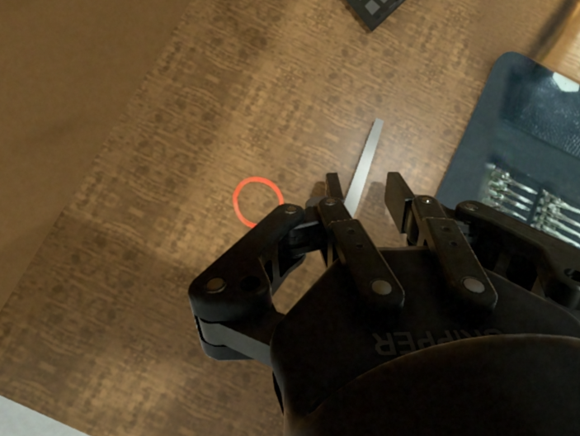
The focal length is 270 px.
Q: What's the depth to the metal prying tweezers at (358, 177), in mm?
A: 173
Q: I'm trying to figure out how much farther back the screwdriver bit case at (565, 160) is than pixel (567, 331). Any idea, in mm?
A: 101
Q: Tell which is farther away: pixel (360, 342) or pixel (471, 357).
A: pixel (360, 342)
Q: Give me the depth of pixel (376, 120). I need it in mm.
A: 172
